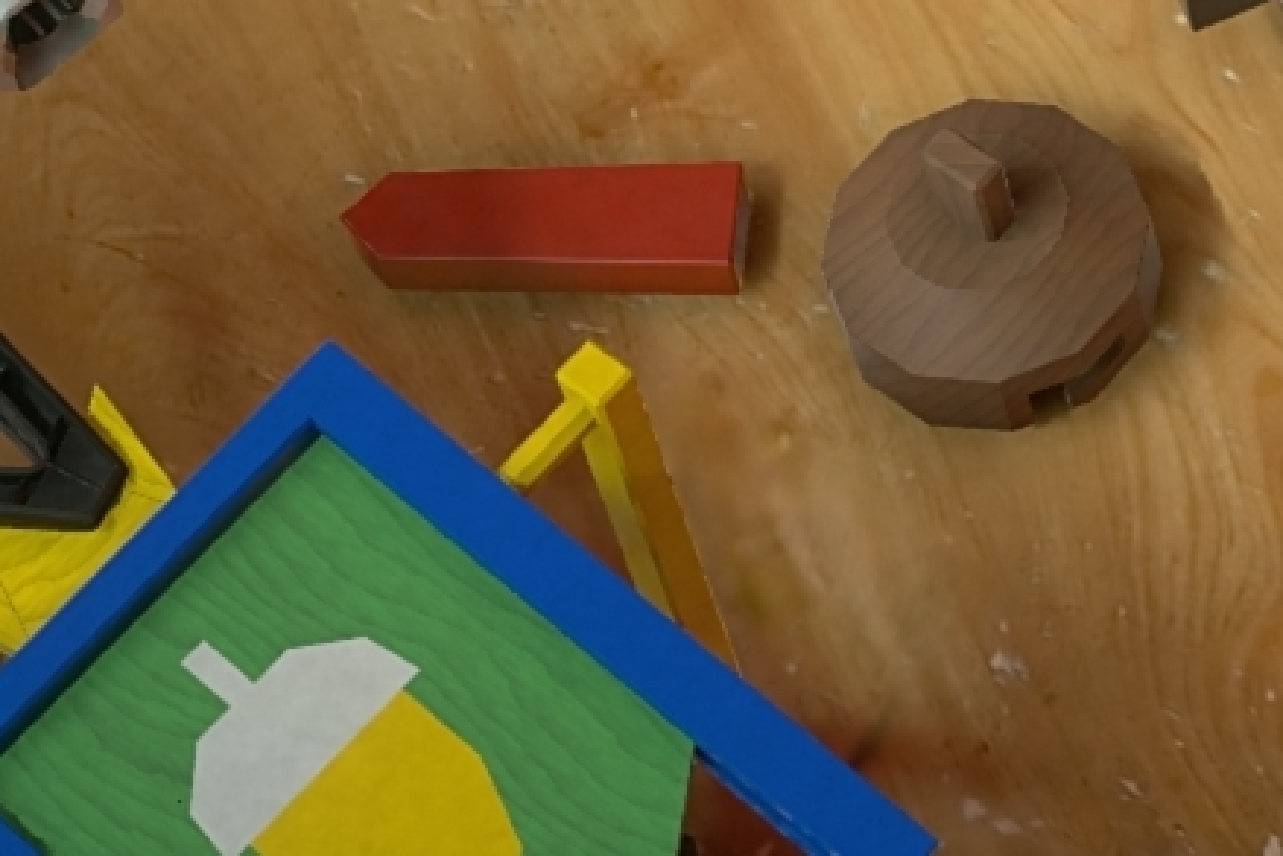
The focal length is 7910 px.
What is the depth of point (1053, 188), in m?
1.63
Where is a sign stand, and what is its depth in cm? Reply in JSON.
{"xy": [30, 609], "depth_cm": 145.8}
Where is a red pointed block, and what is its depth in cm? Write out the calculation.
Position in the image: (530, 214)
Edges: (341, 227), (747, 227)
Apparent span = 747 - 341 = 406 px
Real span: about 8.7 cm
Distance = focal length * real span / apparent span = 7910 * 8.7 / 406 = 169.5 cm
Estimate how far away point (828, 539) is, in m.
1.63
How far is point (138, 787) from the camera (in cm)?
144.4
